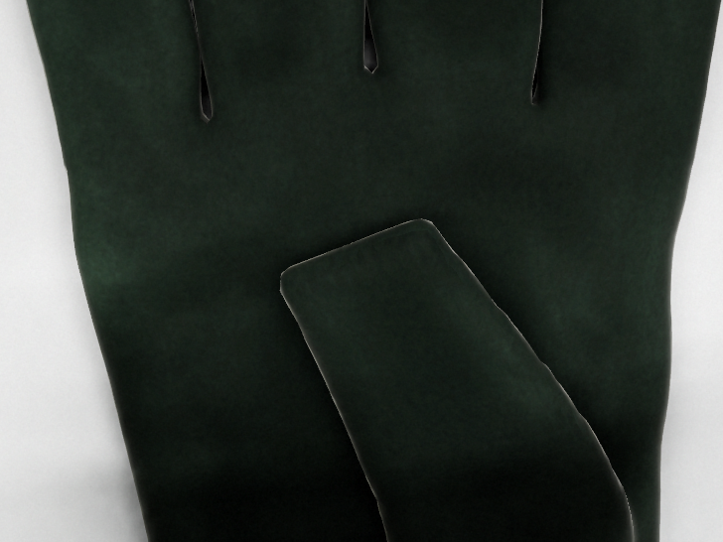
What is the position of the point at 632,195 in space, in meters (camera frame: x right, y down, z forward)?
(0.039, -0.011, 0.127)

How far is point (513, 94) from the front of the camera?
122 mm

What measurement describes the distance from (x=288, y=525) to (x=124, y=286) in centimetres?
4.9

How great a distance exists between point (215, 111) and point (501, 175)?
4.2cm

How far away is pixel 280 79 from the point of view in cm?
12.1

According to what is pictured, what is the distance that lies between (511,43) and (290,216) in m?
0.04

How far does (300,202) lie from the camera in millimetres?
126

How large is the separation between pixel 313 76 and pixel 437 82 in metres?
0.02

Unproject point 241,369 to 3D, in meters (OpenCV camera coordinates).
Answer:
(-0.019, 0.015, 0.137)

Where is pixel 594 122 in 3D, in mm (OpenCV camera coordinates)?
(33, -21, 123)

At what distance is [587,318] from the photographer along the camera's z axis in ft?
0.44

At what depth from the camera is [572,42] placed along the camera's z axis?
12.1cm

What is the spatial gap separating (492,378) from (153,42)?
0.07 m

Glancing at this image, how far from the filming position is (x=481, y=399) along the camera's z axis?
0.13 m

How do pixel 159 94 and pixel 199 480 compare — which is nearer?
pixel 159 94

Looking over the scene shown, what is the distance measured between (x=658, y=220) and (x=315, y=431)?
6.2cm

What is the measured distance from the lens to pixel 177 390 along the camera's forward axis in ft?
0.46

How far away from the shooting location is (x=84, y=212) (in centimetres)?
12.8

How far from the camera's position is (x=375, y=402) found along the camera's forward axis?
0.429 ft
